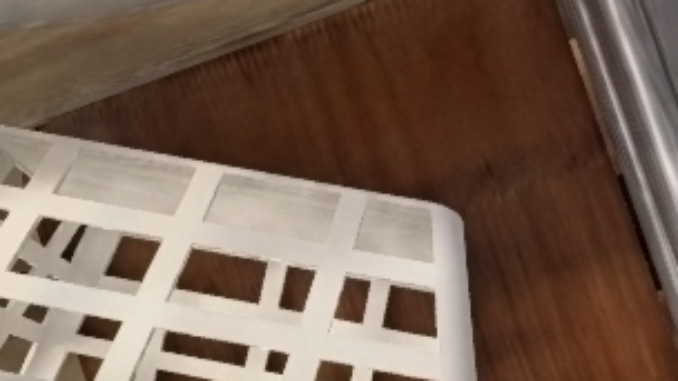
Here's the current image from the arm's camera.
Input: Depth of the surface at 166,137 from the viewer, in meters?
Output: 0.222 m
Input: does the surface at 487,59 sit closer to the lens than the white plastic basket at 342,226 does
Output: No
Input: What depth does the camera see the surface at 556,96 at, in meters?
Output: 0.199 m
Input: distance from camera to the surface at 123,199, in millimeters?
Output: 189 mm
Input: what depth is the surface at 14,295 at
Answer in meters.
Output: 0.138 m
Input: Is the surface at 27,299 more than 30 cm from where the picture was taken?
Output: No
